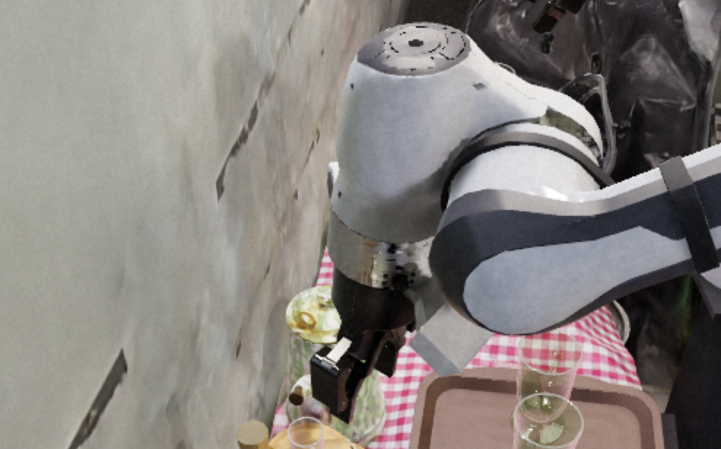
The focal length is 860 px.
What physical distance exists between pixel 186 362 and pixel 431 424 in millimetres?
440

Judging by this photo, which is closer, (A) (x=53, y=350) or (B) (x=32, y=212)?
(B) (x=32, y=212)

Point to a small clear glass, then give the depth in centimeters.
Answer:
[305, 442], 91.7 centimeters

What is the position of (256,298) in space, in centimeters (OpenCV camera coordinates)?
(-11.6, 8.3, 95.8)

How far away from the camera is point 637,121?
1.64m

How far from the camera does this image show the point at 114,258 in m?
0.58

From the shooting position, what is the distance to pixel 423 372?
3.794ft

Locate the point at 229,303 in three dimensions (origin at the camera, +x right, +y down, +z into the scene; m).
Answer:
(-0.130, 0.080, 0.859)

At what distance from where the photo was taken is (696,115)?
5.323ft

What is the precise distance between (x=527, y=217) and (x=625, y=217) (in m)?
0.05

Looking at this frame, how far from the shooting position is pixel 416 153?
539mm

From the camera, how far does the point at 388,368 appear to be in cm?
77.5

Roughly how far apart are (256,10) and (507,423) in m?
0.59

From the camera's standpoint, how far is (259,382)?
1031 millimetres

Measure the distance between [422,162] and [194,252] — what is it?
27.6cm

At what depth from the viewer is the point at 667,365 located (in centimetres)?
198.2
